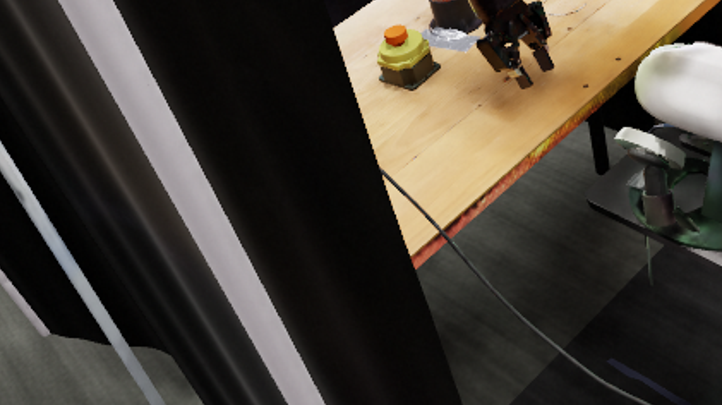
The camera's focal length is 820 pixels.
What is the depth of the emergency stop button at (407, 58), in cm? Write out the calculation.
Actual size ≈ 10.9 cm
Opposite edges: (379, 48), (437, 70)
Apparent size = √((437 - 379)² + (70 - 48)²) = 62 px
Depth = focal length · actual size / apparent size = 820 · 10.9 / 62 = 144.2 cm
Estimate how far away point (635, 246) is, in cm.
208.9
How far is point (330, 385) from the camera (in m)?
0.980
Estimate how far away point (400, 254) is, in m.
0.683
